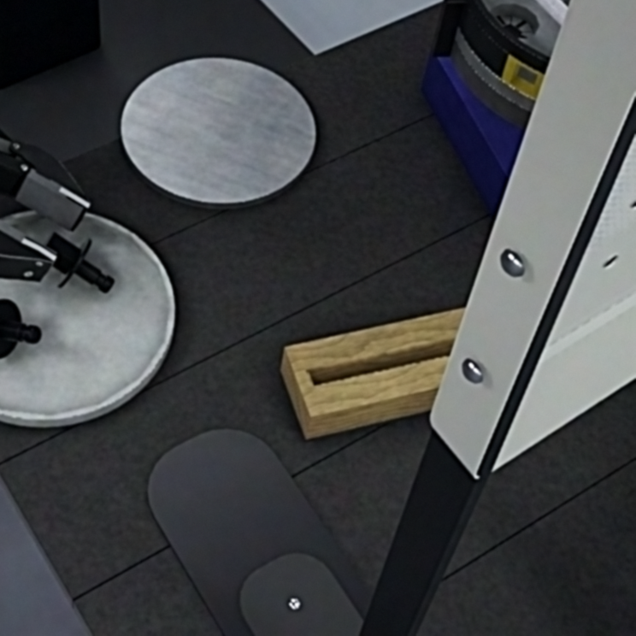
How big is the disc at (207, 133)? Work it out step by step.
Actual size ≈ 12.3 cm
Endpoints: (121, 133), (315, 133)
Size in the image = 315 − 121 = 194 px
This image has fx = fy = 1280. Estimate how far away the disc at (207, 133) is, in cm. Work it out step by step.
Depth = focal length × actual size / size in the image = 1280 × 12.3 / 194 = 81.2 cm
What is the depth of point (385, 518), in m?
0.660
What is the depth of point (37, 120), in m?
1.452
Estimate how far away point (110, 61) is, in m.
1.515
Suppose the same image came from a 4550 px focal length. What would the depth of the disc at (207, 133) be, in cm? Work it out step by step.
Depth = focal length × actual size / size in the image = 4550 × 12.3 / 194 = 288.5 cm
